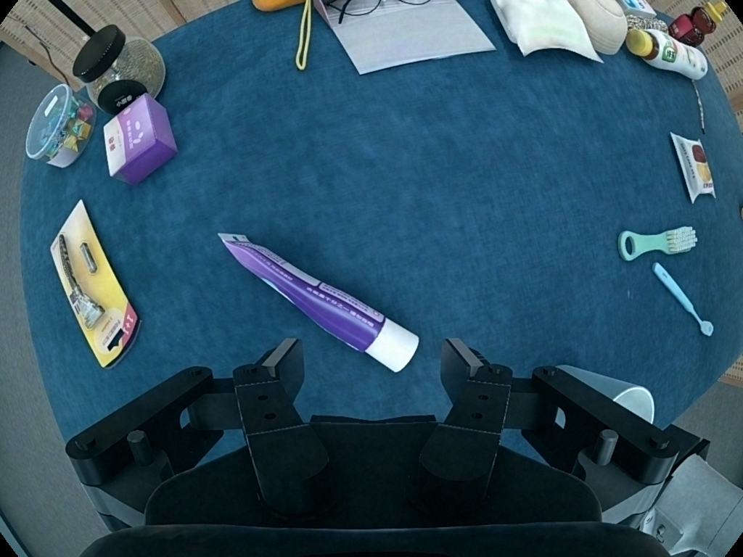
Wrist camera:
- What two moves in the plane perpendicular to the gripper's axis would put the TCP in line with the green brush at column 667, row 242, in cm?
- 35.6 centimeters to the right; 6.8 centimeters up
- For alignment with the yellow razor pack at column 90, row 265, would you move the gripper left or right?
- Left
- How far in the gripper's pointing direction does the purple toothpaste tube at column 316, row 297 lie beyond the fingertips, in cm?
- Approx. 8.1 centimeters
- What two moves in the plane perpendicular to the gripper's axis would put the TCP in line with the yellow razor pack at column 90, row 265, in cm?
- 30.2 centimeters to the left; 4.1 centimeters up
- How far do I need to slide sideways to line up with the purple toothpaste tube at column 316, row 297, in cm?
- 3.9 centimeters to the left
